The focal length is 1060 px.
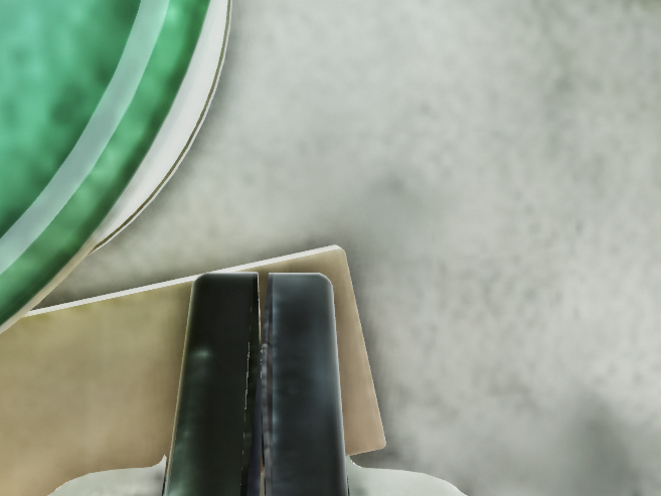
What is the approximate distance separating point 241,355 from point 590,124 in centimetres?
6.3

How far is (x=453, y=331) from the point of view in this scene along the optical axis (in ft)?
0.462

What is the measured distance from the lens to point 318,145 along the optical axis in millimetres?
139

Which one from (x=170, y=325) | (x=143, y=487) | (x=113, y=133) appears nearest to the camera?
(x=113, y=133)

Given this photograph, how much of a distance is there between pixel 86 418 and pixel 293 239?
3.6cm

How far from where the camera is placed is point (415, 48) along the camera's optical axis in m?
0.139

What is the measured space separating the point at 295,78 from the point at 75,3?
0.068m

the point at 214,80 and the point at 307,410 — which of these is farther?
the point at 214,80

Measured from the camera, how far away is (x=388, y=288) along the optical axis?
0.460 feet

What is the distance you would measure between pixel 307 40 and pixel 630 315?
0.056m

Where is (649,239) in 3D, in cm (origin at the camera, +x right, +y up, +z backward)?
(4.2, 0.1, -14.1)

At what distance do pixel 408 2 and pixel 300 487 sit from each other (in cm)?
7.3

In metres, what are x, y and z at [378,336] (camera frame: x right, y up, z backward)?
(0.006, -0.012, -0.140)

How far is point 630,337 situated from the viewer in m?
0.142

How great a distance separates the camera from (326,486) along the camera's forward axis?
3.51 inches

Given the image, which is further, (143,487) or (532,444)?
(532,444)

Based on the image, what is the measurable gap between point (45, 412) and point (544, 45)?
0.257 ft

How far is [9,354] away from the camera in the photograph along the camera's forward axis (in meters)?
0.124

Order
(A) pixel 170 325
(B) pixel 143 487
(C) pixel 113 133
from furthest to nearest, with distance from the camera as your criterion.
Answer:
1. (A) pixel 170 325
2. (B) pixel 143 487
3. (C) pixel 113 133

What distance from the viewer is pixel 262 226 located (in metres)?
0.139

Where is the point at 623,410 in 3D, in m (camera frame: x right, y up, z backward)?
(0.039, -0.022, -0.142)

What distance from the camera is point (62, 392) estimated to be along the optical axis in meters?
0.124
